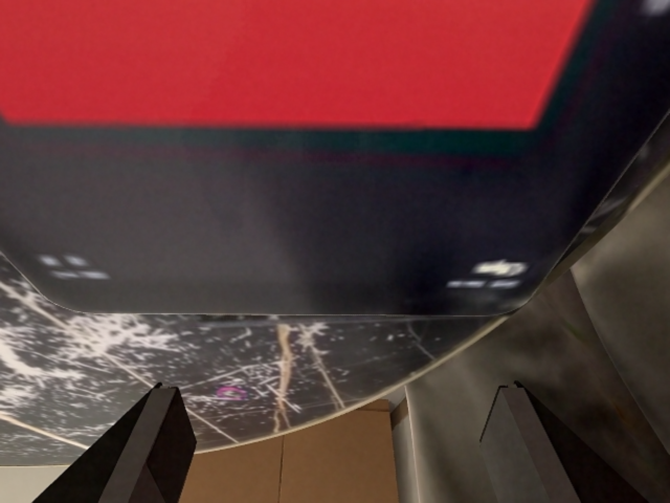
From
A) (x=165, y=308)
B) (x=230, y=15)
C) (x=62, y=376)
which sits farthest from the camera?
(x=62, y=376)

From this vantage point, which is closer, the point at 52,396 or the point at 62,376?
the point at 62,376

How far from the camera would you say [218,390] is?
0.722 ft

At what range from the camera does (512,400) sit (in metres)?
0.096

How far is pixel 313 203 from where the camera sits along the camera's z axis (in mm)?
100

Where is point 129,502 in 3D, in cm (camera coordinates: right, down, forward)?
(-4.2, 5.1, 7.7)

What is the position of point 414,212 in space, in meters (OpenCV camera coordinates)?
(0.021, -0.011, 0.103)

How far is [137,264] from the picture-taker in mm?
118

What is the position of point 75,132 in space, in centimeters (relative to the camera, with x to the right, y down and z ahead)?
(-5.7, -2.6, 8.3)

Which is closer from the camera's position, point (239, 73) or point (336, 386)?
point (239, 73)

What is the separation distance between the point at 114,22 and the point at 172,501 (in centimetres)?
10.9

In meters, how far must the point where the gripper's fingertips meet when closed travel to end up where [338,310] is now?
0.028

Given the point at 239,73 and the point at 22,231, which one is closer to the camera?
the point at 239,73

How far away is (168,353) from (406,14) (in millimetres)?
176

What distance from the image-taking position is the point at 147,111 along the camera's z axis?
0.080m

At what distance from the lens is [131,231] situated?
107 mm

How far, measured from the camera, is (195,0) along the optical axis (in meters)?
0.065

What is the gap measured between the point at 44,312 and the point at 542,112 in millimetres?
188

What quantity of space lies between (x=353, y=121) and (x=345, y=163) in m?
0.011

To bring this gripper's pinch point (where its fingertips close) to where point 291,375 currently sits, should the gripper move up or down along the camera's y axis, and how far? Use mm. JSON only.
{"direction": "down", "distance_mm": 28}

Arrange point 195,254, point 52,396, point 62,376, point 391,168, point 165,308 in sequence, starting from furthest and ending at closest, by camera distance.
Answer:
point 52,396 > point 62,376 > point 165,308 > point 195,254 > point 391,168

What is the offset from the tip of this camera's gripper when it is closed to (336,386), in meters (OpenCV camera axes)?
(0.000, 0.037, 0.099)

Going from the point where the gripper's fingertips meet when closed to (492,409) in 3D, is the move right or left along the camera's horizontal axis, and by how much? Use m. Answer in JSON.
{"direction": "right", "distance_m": 0.043}

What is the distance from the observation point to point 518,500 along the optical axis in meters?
0.090

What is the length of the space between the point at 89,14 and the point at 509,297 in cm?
13.7

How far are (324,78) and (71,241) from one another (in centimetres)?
8.8

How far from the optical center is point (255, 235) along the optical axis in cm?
10.9
